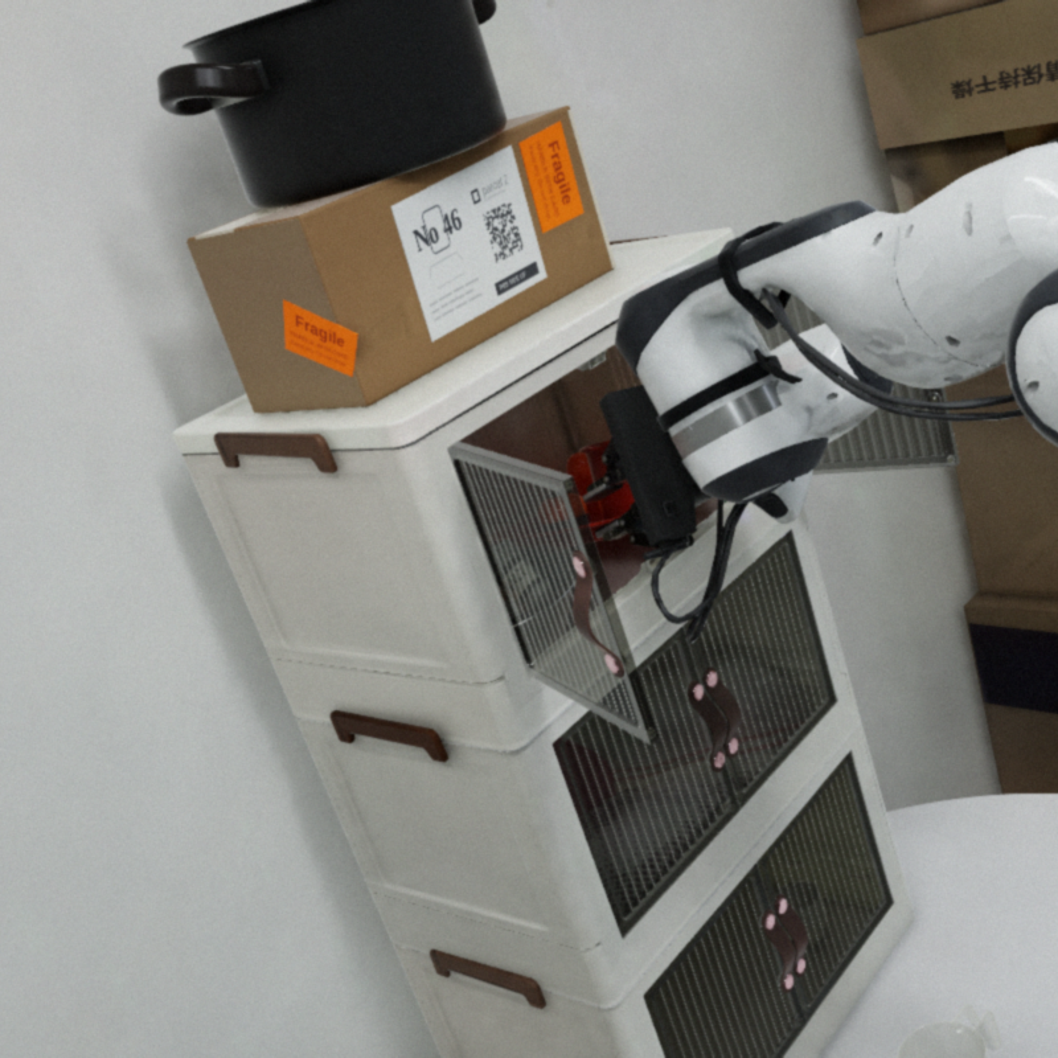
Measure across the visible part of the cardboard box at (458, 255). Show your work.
Physical size ~ 35.9 cm
Edge pixels: (225, 340), (597, 205)
Apparent size = sqrt((597 - 225)**2 + (340 - 205)**2) = 396 px
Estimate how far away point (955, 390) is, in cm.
212.2
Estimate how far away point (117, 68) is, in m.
1.239
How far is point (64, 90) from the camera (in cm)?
120.6
